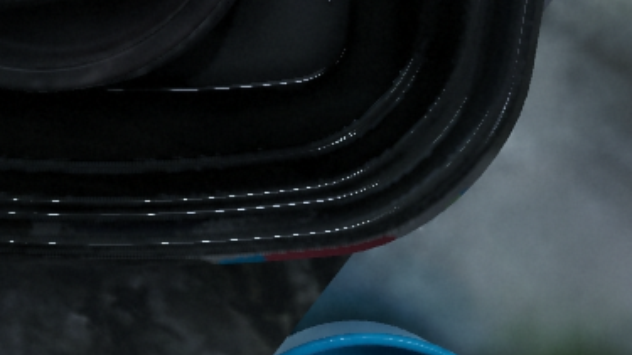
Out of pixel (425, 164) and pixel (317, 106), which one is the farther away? pixel (317, 106)
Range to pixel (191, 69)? 16.4 cm
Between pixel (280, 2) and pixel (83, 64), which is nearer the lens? pixel (83, 64)
